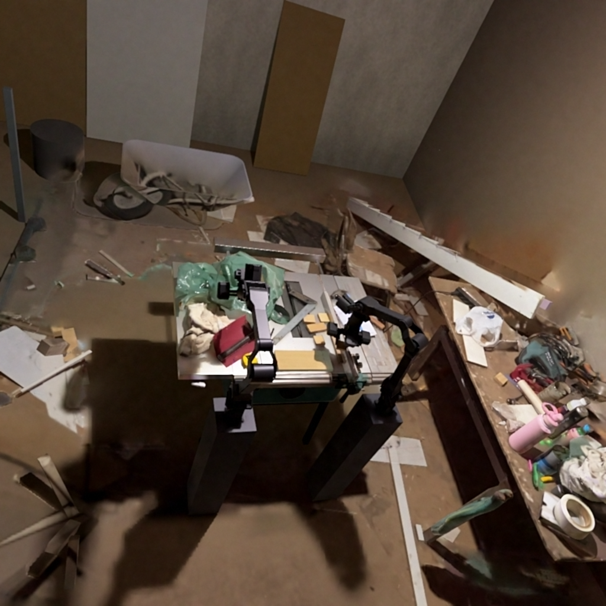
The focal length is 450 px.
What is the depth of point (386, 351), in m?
2.099
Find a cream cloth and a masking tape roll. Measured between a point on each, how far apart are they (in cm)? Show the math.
Cream cloth: pixel (199, 336), depth: about 176.1 cm
Masking tape roll: pixel (574, 530), depth: about 165.8 cm
Difference across the image: about 156.9 cm
Depth difference = 176.1 - 165.8 = 10.3 cm
Total distance = sqrt(difference across the image^2 + depth difference^2) = sqrt(156.9^2 + 10.3^2) = 157.2 cm
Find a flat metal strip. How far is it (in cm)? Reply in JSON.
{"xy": [300, 297], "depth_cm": 214.2}
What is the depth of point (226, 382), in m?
1.995
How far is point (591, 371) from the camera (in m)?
2.354
